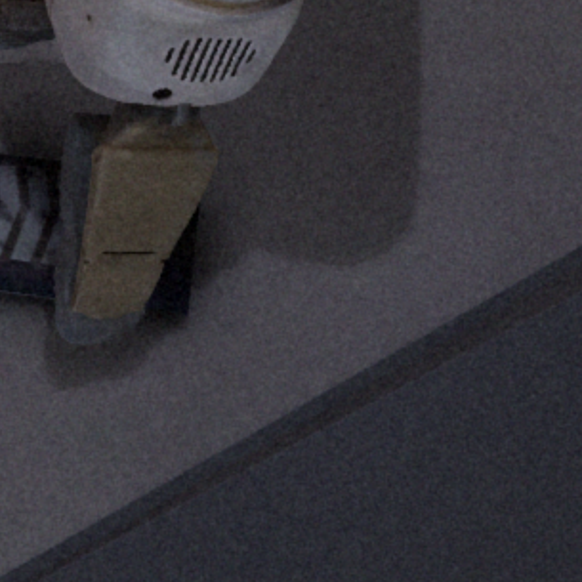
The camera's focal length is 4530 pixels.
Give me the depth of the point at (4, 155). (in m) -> 1.71
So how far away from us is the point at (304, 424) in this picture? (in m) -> 1.69
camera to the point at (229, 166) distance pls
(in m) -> 1.73
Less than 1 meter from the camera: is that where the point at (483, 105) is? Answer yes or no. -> No.
